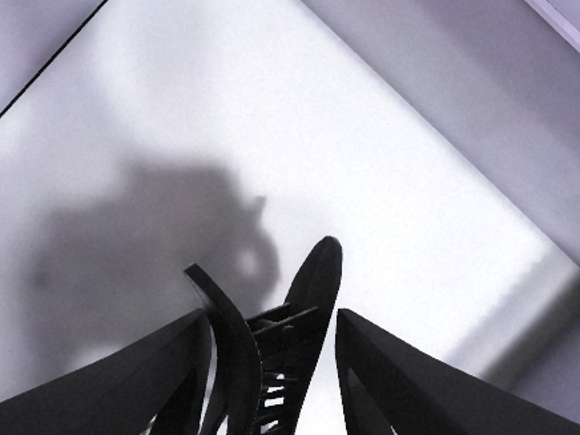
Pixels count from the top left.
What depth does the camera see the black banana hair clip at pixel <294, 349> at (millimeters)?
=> 71 mm
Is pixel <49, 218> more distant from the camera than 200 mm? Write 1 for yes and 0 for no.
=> 0
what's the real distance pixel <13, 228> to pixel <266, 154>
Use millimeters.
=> 104 mm
